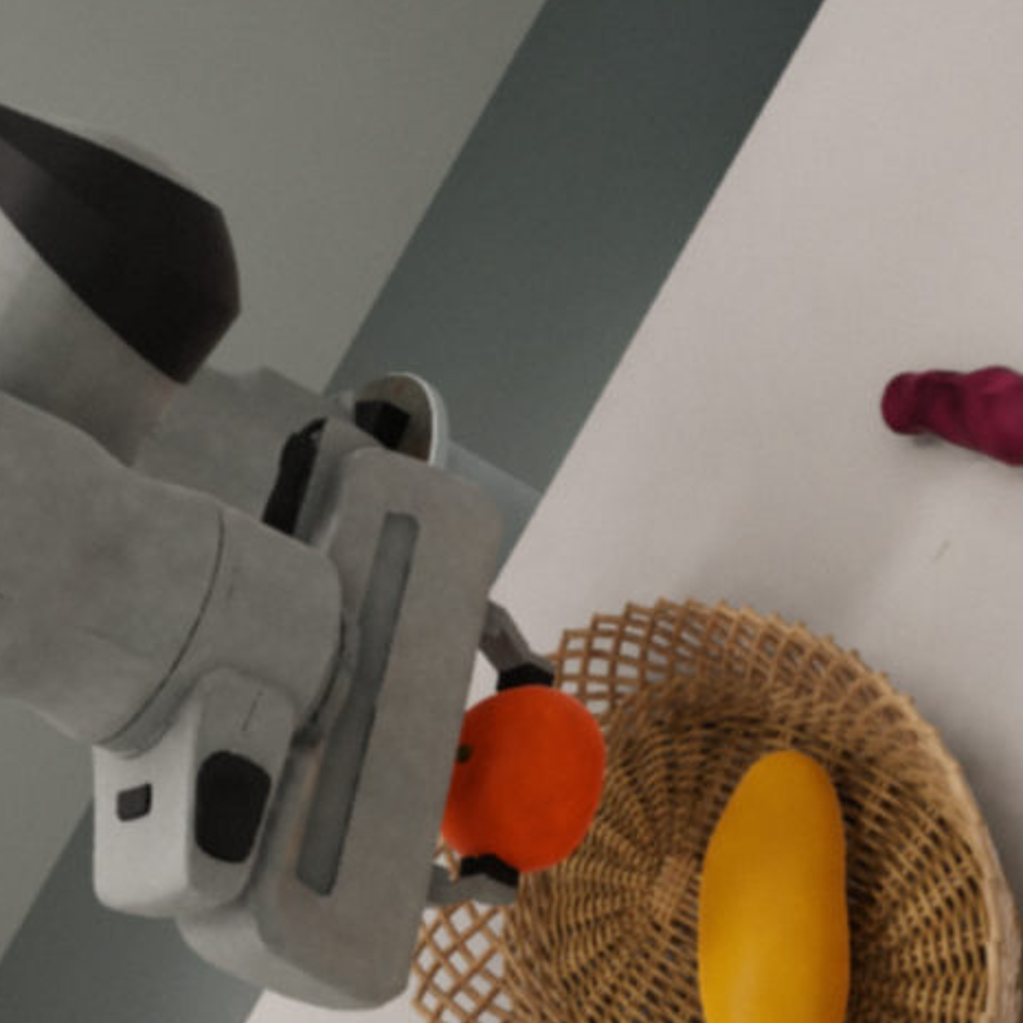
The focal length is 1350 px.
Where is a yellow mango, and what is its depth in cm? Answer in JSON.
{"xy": [773, 958], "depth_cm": 45.0}
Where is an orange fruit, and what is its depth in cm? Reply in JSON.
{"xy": [534, 791], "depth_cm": 49.7}
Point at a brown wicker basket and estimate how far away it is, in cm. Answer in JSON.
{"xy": [659, 879], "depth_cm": 57.0}
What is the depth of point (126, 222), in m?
0.43
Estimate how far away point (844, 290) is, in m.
0.66
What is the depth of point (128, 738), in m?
0.41
